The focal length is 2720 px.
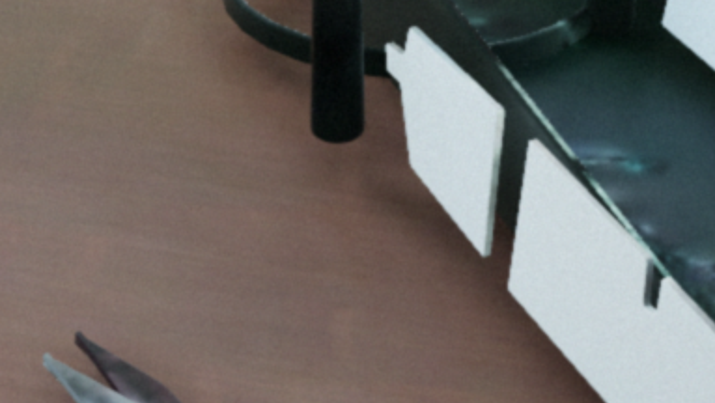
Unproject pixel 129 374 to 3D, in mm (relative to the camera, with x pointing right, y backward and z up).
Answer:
(-38, -453, -29)

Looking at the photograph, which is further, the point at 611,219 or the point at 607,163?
the point at 607,163

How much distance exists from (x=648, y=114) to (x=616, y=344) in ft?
0.342

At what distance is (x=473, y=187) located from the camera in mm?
479

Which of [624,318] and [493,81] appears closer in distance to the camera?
[624,318]

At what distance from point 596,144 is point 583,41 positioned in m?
0.043

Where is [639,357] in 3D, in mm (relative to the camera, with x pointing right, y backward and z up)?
(45, -434, -25)

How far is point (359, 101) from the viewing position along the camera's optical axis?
0.522m

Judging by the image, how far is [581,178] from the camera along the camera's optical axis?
0.464m

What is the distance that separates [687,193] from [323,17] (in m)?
0.076

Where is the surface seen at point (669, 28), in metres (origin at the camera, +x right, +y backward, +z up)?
(0.063, -0.550, 0.035)

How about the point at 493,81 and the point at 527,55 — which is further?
the point at 527,55

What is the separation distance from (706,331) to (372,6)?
0.160m

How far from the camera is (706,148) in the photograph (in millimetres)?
524

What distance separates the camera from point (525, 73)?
55.0 centimetres

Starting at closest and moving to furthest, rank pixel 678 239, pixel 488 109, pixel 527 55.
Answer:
pixel 488 109 → pixel 678 239 → pixel 527 55

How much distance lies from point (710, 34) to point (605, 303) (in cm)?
11.0

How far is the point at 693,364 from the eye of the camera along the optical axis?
0.418 m

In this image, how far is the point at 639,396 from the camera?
1.435ft

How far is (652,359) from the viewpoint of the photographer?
1.412 feet

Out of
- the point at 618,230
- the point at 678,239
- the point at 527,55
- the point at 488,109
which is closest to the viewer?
the point at 618,230

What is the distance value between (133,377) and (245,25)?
13.1 centimetres

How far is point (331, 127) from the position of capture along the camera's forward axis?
1.715ft
